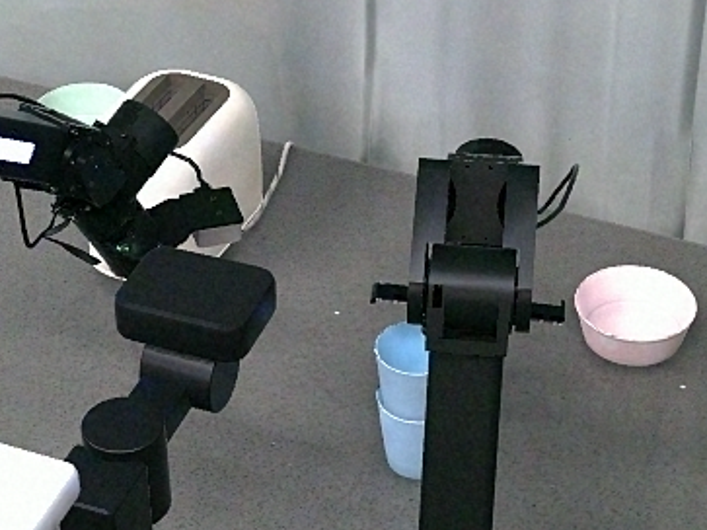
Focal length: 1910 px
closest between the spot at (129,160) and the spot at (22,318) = the spot at (129,160)
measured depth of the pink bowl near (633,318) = 2.0 m
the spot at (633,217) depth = 2.2 m
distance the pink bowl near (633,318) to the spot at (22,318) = 0.7 m
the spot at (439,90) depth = 2.2 m
